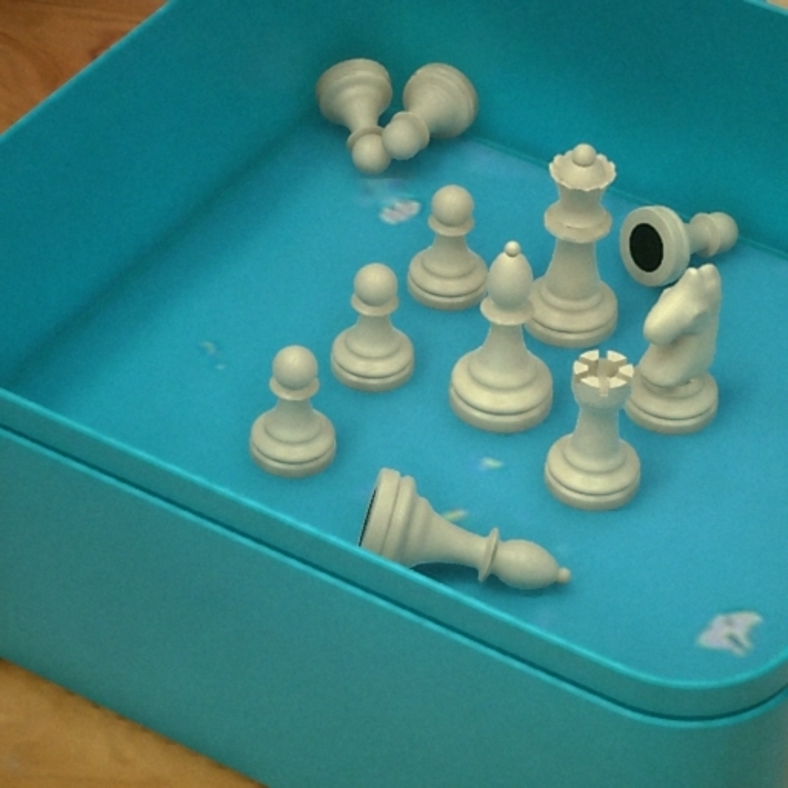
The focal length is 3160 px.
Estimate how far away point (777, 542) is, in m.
0.58
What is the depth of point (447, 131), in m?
0.68
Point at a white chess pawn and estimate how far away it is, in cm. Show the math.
Location: (439, 270)
Edges: (447, 186), (447, 310)
Size in pixels = 310 - 186 = 124 px
Real size ≈ 2.6 cm
Depth = focal length × real size / size in pixels = 3160 × 2.6 / 124 = 66.3 cm
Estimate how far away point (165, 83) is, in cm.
62.1
